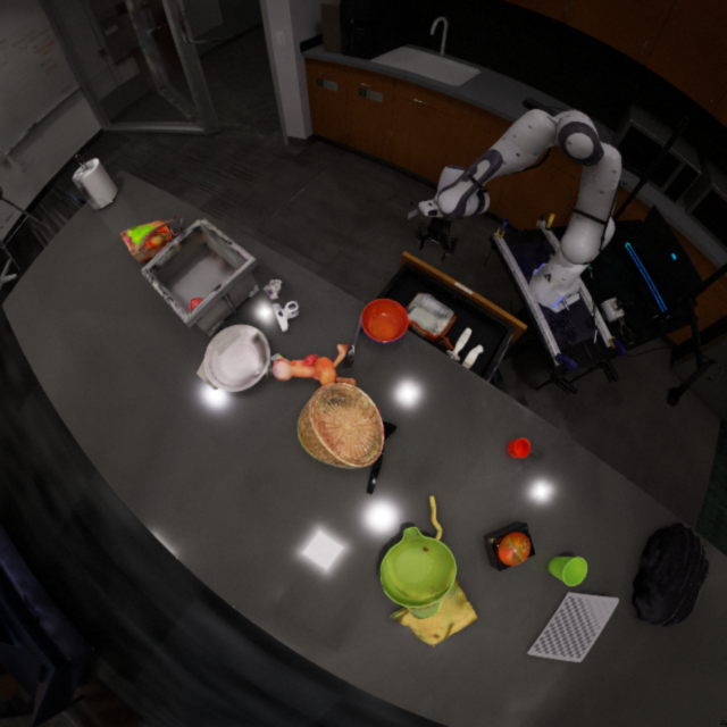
From this vantage point, how far off is the green bowl located at 406,570? (Unit: cm) 83 cm
Say which is more distant from the camera: the spot at pixel 629,320 or the orange plush toy located at 322,373. the spot at pixel 629,320
Range to the spot at pixel 377,1? (Unit: cm) 137 cm
Depth of the red bowl located at 389,317 from the viewer? (Unit: cm) 107 cm
Tell me the distance from the camera to the gray bin located at 181,277. (Unit: cm) 113 cm
Find the real distance, not the image one, between the spot at pixel 674,612 and the red bowl located at 389,317. (Unit: cm) 142 cm
Need depth of the spot at pixel 674,612 from the camera. (Unit: cm) 63 cm
The spot at pixel 414,274 vs the spot at pixel 551,140, which is nearer the lens? the spot at pixel 551,140
